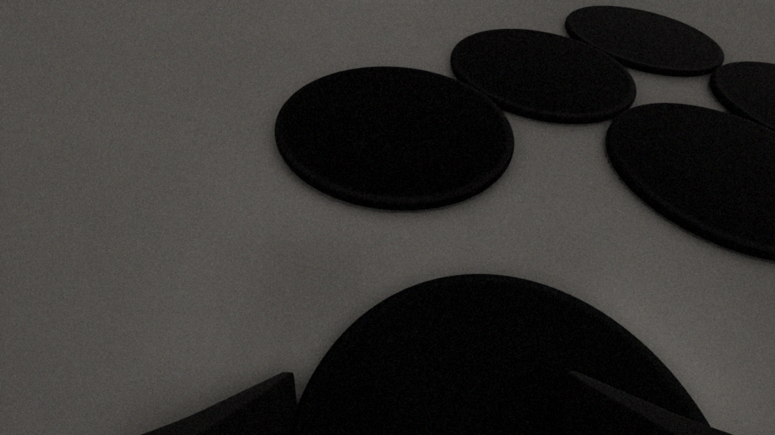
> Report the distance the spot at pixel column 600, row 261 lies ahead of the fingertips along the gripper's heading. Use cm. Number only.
5.4
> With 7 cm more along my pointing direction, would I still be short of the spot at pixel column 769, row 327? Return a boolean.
false
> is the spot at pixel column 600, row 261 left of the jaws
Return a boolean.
false
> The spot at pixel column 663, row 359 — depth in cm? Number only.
12.4
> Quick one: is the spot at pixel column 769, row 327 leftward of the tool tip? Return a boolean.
false
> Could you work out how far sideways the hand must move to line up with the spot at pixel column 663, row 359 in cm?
7.4 right
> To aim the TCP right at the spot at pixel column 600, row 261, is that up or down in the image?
up
